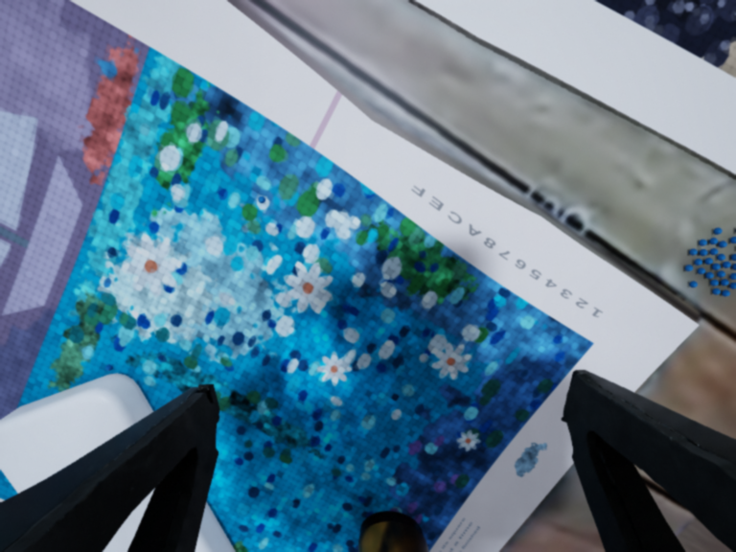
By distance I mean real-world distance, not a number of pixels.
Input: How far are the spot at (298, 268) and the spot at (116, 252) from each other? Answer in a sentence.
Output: The estimated distance from the spot at (116, 252) to the spot at (298, 268) is 69mm.
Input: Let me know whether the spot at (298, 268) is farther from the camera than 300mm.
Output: no
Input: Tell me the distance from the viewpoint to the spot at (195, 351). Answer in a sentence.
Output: In camera coordinates, the spot at (195, 351) has a depth of 154mm.
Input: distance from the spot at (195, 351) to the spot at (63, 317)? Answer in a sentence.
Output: The actual distance between the spot at (195, 351) and the spot at (63, 317) is close to 53mm.
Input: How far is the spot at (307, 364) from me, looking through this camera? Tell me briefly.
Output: From the lens, the spot at (307, 364) is about 155mm away.
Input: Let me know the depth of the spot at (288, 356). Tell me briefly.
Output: The spot at (288, 356) sits 155mm from the camera.
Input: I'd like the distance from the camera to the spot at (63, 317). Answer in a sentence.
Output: The estimated depth of the spot at (63, 317) from the camera is 151mm.
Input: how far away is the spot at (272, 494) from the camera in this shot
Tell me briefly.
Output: The spot at (272, 494) lies at roughly 172mm from the camera.
